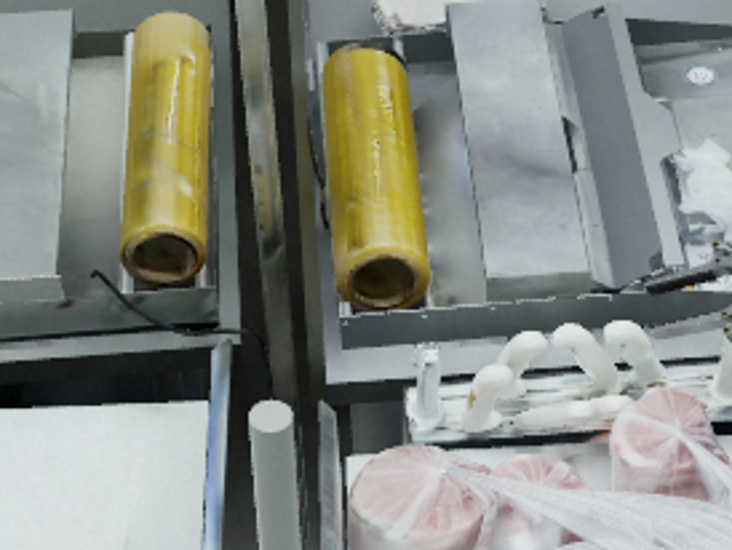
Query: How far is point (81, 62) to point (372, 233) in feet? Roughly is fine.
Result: 2 ft.
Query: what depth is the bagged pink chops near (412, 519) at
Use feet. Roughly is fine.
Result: 8 ft.
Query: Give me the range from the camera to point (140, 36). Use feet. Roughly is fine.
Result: 10 ft.
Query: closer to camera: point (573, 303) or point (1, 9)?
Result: Point (573, 303).
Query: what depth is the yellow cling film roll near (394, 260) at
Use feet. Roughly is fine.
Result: 9 ft.
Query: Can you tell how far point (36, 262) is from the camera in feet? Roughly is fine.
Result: 9 ft.
